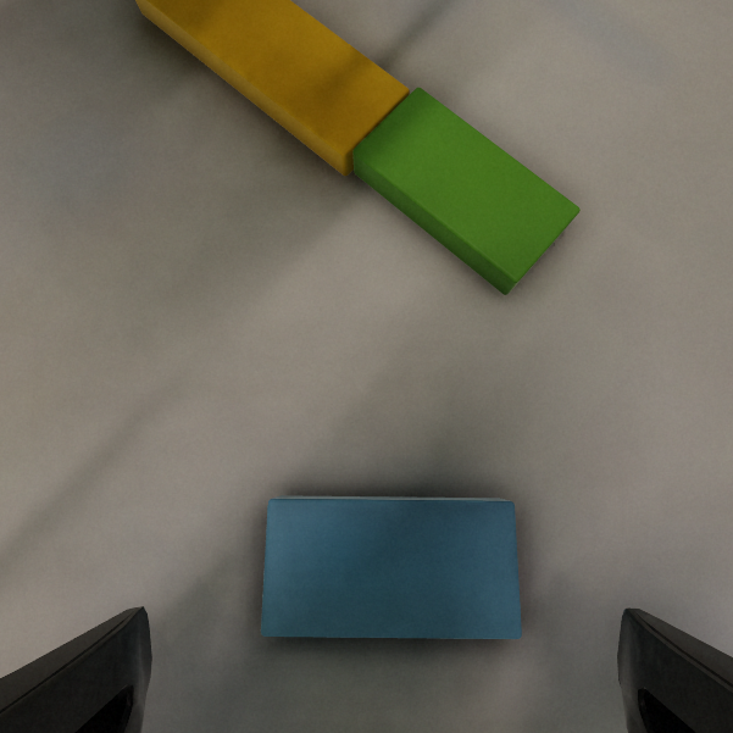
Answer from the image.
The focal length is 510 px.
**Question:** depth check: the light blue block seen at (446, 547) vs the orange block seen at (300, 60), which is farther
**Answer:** The orange block

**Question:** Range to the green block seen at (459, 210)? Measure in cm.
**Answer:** 14.7 cm

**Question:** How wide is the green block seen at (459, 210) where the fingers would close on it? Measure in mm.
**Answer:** 33 mm

